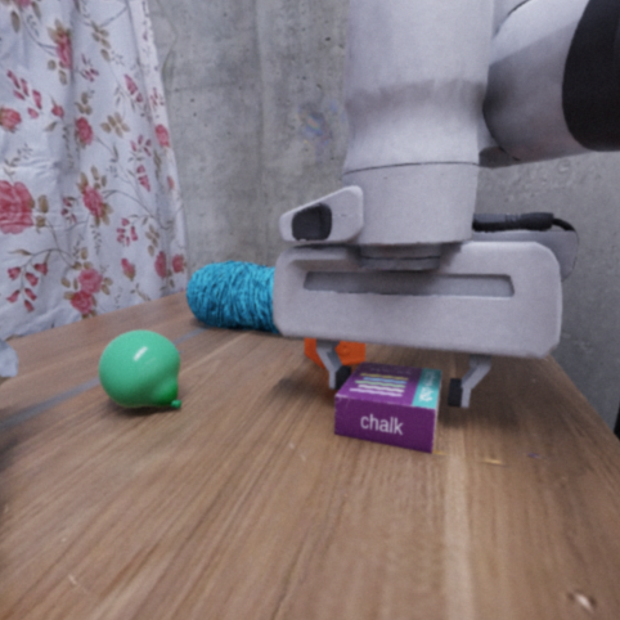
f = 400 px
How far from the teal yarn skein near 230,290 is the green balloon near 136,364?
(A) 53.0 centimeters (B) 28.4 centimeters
(B)

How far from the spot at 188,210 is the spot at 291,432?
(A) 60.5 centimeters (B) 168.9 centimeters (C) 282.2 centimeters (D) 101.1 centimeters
(D)

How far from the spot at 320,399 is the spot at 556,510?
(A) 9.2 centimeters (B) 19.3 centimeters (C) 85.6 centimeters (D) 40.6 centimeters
(B)

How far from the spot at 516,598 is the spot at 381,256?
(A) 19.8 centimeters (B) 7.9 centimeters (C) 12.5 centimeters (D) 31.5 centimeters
(A)

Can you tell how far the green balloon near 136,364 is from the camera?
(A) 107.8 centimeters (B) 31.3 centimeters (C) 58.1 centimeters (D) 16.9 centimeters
(B)

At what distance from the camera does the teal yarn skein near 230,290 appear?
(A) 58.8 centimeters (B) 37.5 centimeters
(A)

